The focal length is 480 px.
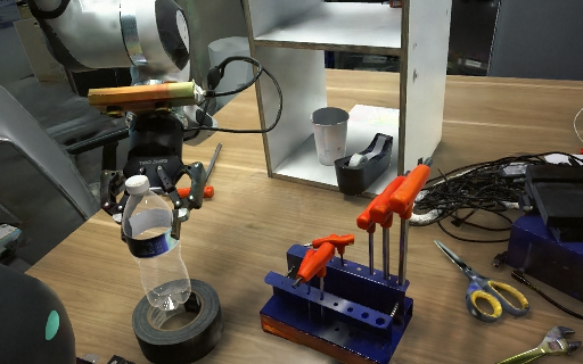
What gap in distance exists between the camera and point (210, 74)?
702 millimetres

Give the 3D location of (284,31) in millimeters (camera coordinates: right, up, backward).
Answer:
(-15, 296, -947)

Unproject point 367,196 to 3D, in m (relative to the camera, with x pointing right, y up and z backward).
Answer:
(0.154, -0.029, -0.981)

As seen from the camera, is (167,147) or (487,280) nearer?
(167,147)

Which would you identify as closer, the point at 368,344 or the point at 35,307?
the point at 35,307

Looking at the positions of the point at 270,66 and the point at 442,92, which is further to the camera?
the point at 442,92

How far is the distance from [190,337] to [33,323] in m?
0.498

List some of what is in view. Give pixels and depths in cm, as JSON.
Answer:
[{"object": "short orange hex keys", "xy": [319, 265], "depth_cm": 61.2}, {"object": "clear plastic bottle", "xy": [146, 207], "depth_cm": 59.4}]

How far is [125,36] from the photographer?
0.622 metres

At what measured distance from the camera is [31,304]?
19.5cm

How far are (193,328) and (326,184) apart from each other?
44.9cm

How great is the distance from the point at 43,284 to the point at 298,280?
1.311 feet

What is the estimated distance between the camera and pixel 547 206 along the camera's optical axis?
2.346ft

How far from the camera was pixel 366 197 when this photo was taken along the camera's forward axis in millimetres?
984

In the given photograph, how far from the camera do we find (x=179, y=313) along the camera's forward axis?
2.515 ft

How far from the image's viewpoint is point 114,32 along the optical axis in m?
0.620

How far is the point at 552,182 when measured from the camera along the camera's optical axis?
76.4 cm

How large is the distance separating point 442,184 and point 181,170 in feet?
1.709
